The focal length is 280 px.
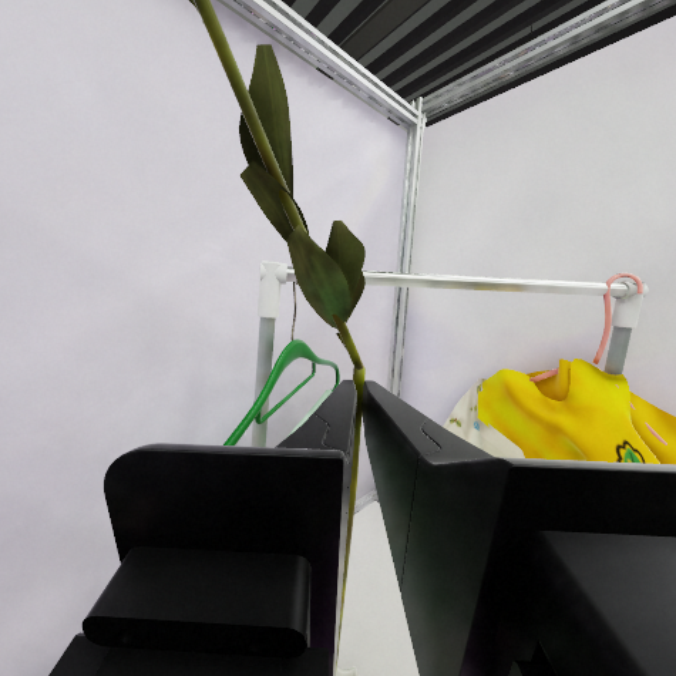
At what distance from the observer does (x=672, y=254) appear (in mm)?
424

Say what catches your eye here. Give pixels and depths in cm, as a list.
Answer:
- clothes rack (579,288): 36.7 cm
- green clothes hanger (298,349): 32.0 cm

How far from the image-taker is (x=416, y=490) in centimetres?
5.8

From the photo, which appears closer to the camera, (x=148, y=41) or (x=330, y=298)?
(x=330, y=298)

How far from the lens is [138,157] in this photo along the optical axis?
1.082 feet

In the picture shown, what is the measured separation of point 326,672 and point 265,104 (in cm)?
10.3

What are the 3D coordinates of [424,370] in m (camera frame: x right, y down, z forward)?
(0.206, 0.073, 0.718)

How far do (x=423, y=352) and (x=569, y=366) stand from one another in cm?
31.5

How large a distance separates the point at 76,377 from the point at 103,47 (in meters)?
0.398

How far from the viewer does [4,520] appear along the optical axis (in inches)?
12.24

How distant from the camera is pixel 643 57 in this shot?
0.417 meters

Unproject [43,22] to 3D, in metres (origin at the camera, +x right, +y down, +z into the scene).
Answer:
(-0.318, -0.340, 0.254)

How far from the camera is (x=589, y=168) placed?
0.470 metres

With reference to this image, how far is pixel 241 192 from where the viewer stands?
1.400ft

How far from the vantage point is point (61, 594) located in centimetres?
36.3

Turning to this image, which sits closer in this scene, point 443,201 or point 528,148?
point 528,148

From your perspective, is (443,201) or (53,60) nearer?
(53,60)

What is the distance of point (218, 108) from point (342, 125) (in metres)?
0.259
